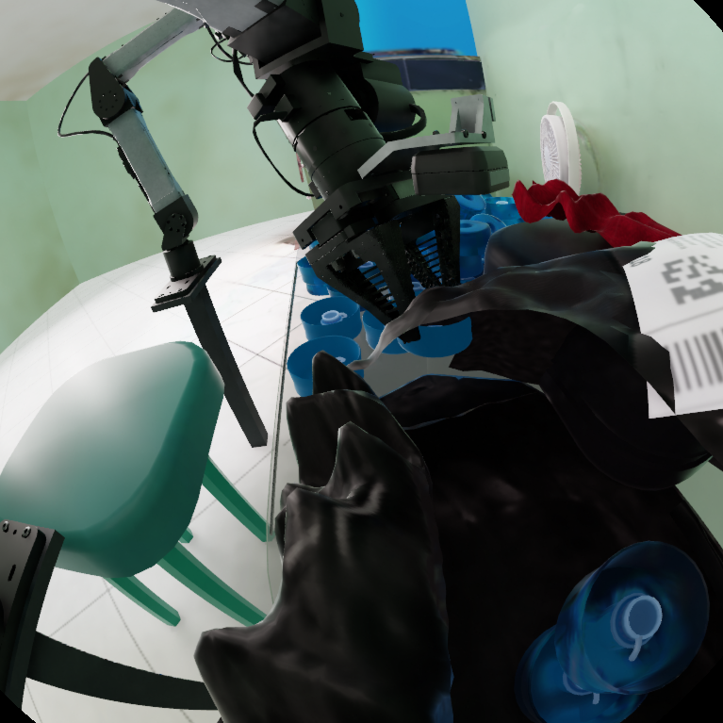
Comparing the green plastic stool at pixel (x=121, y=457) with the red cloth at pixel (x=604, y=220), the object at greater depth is the green plastic stool.
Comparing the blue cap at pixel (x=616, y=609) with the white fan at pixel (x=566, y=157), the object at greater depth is the white fan.
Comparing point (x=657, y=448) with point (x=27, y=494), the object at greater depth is point (x=27, y=494).
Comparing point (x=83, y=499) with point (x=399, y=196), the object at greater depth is point (x=83, y=499).
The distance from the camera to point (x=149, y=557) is 21.1 cm.
